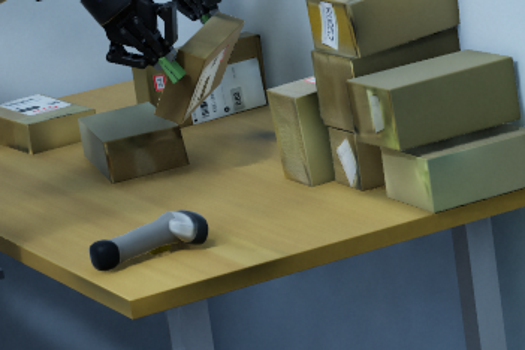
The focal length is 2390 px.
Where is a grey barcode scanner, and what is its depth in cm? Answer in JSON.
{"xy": [169, 231], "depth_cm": 306.4}
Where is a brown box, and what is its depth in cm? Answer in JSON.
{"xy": [204, 47], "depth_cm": 336.5}
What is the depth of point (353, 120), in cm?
316.2
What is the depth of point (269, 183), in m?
3.35
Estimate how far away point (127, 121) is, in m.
3.55
